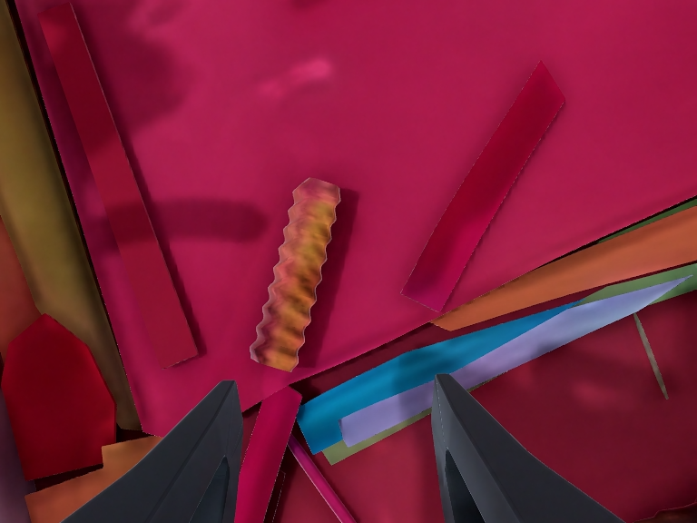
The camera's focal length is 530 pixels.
1. If I'm looking through this camera, how far away is the flat red scrap at (63, 436)? Spell it out.
One hundred seventy-five millimetres
2. Judging from the image, how far is the orange spring at (280, 350) from the long blue strip at (319, 420)? Spell it out.
Thirty-one millimetres
3. Can you tell how far the orange spring at (280, 350) is from the camera? Spell it out.
One hundred sixty-two millimetres
